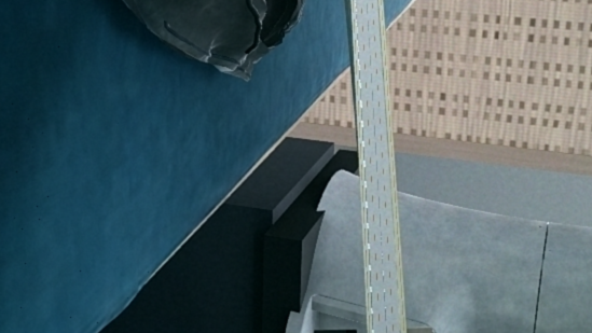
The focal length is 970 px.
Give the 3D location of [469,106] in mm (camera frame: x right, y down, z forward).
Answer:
(258, -90, 1444)

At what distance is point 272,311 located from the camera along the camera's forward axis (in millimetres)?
587

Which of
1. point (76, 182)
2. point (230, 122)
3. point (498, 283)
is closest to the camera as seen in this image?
point (76, 182)

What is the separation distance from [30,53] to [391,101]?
1.197 m

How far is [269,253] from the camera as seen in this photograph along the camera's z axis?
22.63 inches

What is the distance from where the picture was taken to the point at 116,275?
1.267ft

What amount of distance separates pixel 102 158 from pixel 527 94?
1.131 meters

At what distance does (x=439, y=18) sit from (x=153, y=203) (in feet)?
3.482

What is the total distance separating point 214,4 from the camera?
364mm

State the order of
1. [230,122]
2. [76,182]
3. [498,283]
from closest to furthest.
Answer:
[76,182] → [230,122] → [498,283]

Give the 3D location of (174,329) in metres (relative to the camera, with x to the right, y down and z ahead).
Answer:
(-0.078, 0.104, 0.631)

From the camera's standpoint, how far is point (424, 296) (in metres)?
0.581

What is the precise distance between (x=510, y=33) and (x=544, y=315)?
0.877 meters

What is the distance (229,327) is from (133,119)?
0.870 feet

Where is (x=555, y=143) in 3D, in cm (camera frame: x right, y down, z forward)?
(38.2, -3.3, 142.4)

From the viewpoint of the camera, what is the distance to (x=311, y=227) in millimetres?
584

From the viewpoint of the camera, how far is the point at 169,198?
1.399 ft

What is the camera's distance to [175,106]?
0.419 meters

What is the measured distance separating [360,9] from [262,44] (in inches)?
11.25

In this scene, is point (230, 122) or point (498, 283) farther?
point (498, 283)

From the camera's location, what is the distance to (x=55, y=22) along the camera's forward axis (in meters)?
0.317
